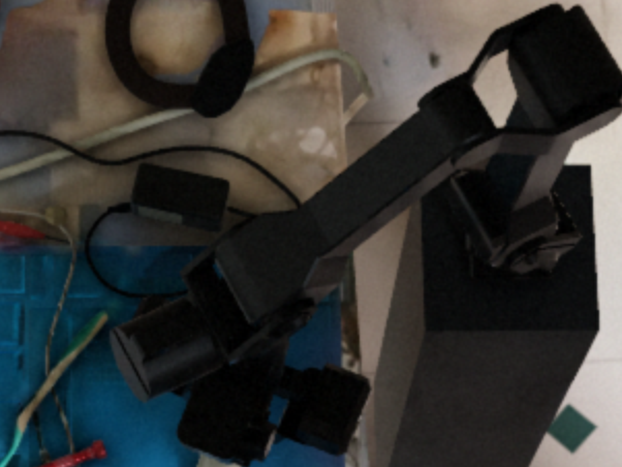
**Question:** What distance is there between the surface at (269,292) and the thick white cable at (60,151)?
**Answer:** Looks like 0.38 m.

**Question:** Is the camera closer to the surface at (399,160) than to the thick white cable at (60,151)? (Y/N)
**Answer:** Y

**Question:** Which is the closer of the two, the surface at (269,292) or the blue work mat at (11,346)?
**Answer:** The surface at (269,292) is closest.

